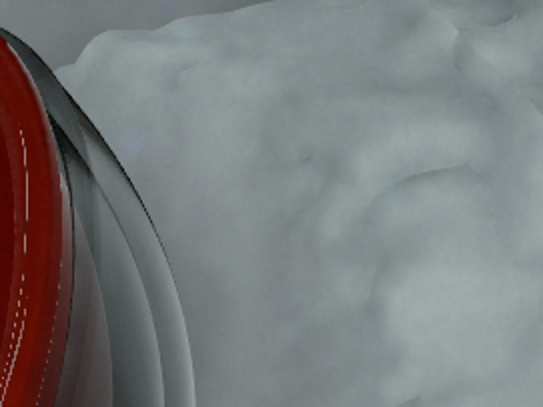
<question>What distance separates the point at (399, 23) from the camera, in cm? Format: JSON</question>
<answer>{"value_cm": 34.6}</answer>
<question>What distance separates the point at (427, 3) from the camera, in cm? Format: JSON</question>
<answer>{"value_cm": 33.9}</answer>
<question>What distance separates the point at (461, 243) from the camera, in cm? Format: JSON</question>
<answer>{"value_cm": 30.6}</answer>
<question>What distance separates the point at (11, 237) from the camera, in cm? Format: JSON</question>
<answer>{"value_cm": 34.7}</answer>
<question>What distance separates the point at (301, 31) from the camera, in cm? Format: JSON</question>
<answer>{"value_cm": 35.8}</answer>
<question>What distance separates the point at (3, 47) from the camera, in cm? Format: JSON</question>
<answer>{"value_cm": 30.7}</answer>
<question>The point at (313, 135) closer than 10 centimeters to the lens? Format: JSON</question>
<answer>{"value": false}</answer>
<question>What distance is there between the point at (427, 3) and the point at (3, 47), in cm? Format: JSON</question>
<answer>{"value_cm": 7.3}</answer>
